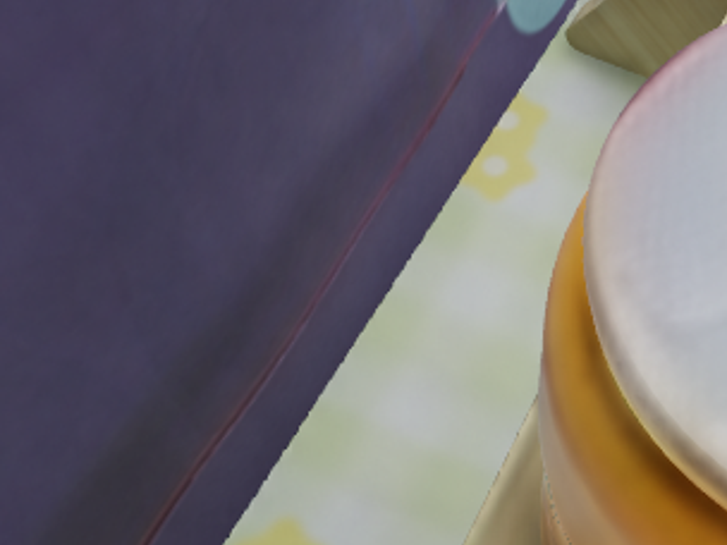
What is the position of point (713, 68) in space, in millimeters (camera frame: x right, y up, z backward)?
(32, 19, -85)

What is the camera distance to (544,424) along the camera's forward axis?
0.339 ft

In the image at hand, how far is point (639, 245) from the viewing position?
0.255 feet

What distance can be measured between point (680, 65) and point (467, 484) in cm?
22.8

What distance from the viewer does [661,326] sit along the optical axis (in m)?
0.074

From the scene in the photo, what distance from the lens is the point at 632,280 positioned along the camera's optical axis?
0.076m

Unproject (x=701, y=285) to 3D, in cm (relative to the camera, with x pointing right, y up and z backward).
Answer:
(2.7, -0.1, -7.5)

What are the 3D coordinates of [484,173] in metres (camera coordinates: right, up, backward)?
(0.045, 0.037, -0.355)

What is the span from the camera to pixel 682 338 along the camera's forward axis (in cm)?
7.3

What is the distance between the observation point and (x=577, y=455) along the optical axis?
8.8cm

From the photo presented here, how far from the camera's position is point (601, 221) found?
0.261 feet

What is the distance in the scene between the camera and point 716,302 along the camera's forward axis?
74 millimetres

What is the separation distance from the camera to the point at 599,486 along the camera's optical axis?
3.36 inches
